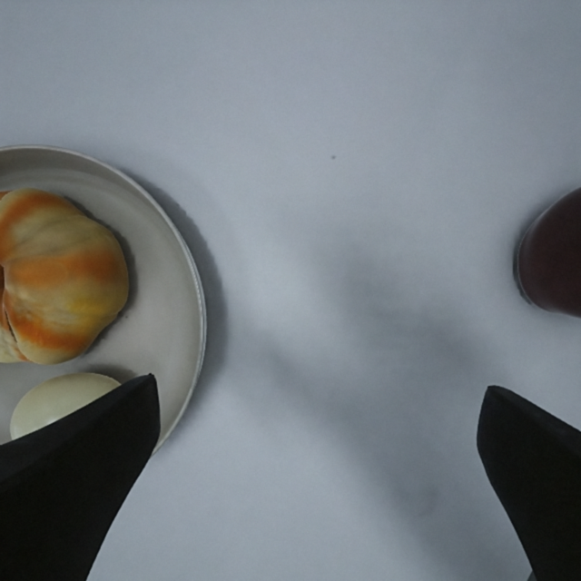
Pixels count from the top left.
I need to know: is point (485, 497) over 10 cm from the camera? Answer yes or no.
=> yes
